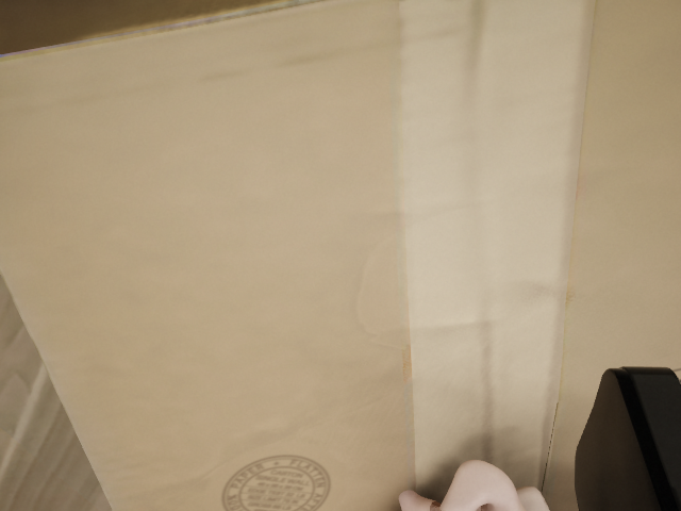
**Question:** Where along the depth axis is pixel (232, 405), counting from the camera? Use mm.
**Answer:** The depth is 341 mm.

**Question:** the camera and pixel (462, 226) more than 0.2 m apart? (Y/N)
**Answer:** Y.

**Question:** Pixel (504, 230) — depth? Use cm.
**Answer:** Around 31.2 cm.

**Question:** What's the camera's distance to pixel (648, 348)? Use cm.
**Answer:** Estimated at 37.0 cm.

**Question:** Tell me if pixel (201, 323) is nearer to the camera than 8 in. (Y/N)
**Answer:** N.

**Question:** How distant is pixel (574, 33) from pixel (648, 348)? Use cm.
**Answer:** Close to 17.0 cm.

